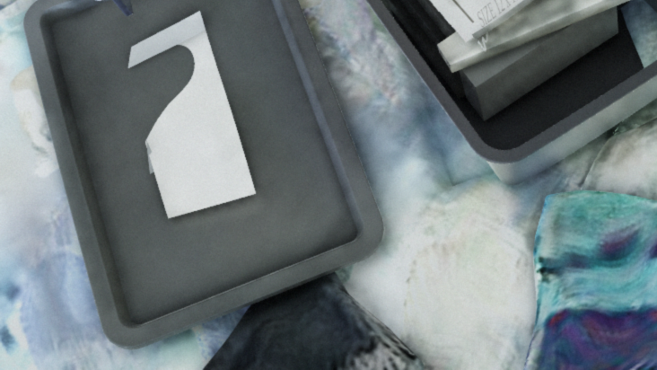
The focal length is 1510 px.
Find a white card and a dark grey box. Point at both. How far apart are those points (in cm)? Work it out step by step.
White card: pixel (211, 153), depth ≈ 134.9 cm
Dark grey box: pixel (541, 129), depth ≈ 135.2 cm
Offset across the image ≈ 29.6 cm
Depth offset = 135.2 - 134.9 = 0.3 cm
Total distance = sqrt(offset across the image^2 + depth offset^2) = sqrt(29.6^2 + 0.3^2) = 29.6 cm
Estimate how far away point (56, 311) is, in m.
1.31
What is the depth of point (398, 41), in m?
1.28
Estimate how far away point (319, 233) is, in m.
1.31
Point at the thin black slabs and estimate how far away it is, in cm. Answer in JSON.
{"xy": [433, 30], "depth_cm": 135.0}
